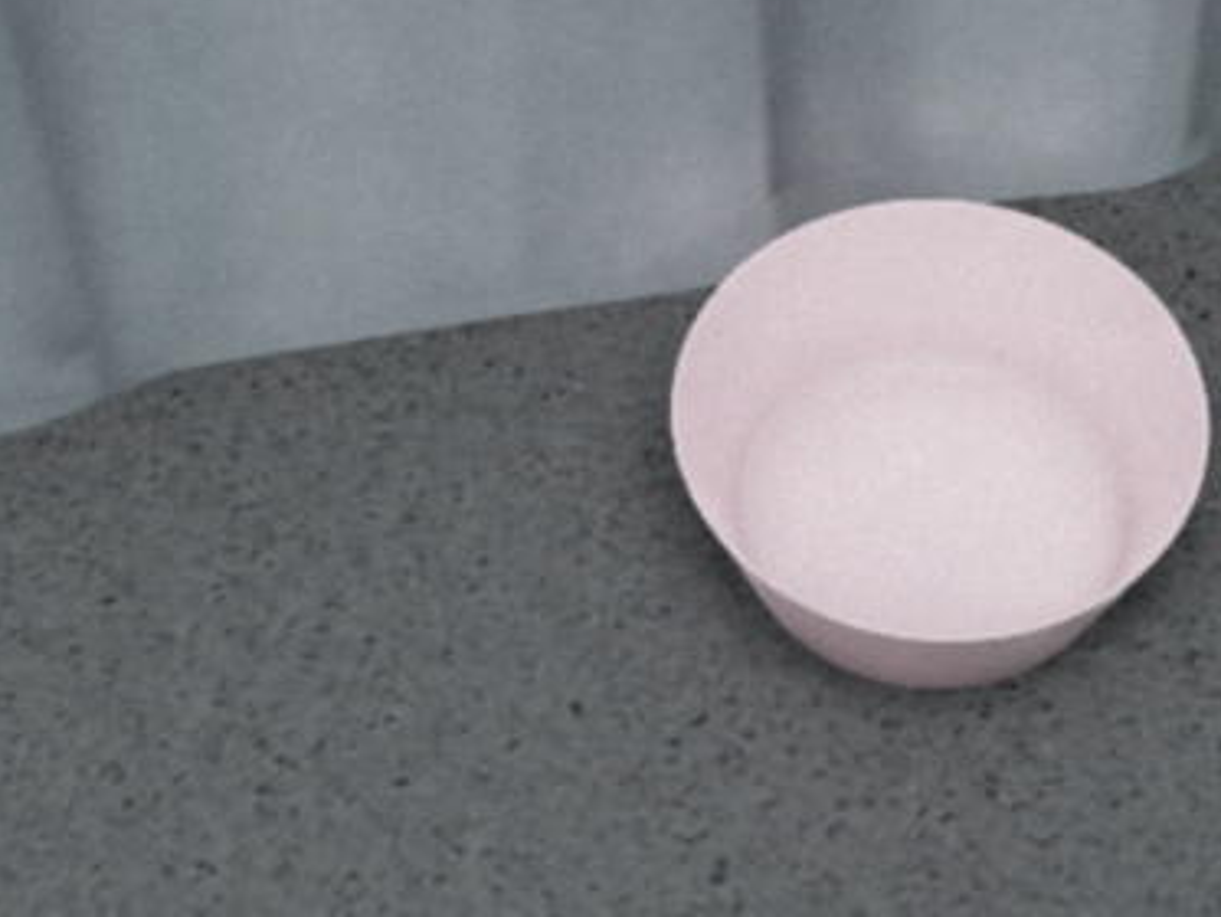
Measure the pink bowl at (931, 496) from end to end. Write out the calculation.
Actual span ≈ 11.0 cm
Endpoints: (759, 250), (1111, 602)
Span in pixels = √((1111 - 759)² + (602 - 250)²) = 498 px
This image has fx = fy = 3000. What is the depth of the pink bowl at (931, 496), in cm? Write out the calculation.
Depth = focal length × actual span / span in pixels = 3000 × 11.0 / 498 = 66.3 cm
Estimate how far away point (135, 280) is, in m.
0.686
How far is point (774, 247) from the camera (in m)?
0.672
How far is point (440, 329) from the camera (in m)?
0.714
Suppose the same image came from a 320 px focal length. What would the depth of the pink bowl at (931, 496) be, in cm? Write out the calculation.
Depth = focal length × actual span / span in pixels = 320 × 11.0 / 498 = 7.1 cm
